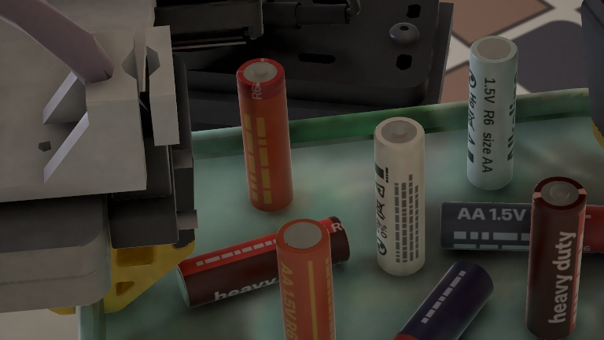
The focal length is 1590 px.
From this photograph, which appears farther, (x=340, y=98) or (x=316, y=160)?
(x=340, y=98)

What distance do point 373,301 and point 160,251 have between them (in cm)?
6.3

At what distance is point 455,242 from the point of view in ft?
1.475

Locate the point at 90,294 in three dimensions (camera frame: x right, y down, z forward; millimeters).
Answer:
(-45, 27, 340)

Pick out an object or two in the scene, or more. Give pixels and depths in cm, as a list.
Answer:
- battery (207, 275): 43.7 cm

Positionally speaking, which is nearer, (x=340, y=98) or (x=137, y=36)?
(x=137, y=36)

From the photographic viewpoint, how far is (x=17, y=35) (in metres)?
0.353

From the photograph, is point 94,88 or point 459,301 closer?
point 94,88

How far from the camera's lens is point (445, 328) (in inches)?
16.46

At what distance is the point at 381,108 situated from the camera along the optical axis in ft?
2.048

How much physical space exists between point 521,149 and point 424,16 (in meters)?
0.176

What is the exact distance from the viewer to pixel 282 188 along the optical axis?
1.532 feet

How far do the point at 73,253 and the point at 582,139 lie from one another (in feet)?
0.696

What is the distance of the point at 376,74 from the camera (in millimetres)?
624

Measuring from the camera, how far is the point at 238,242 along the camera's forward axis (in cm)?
46.4

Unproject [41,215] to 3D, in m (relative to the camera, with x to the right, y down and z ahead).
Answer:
(-0.054, 0.009, 0.330)

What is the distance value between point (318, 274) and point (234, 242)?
0.073m

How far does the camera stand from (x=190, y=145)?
0.400m
